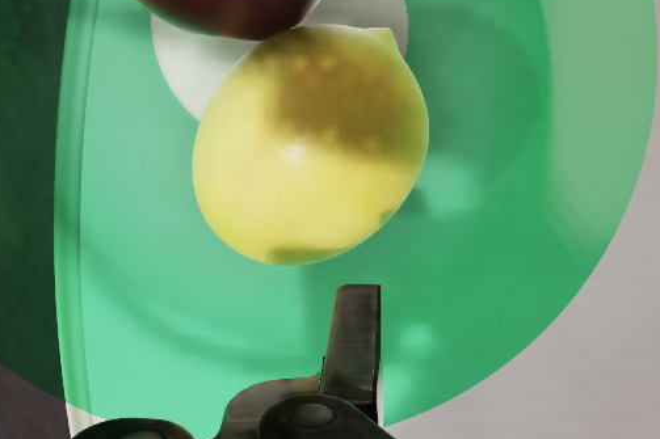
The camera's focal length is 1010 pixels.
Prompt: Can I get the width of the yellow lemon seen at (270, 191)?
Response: Approx. 2.2 in.

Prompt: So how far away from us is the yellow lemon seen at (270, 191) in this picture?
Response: Approx. 8.6 in.

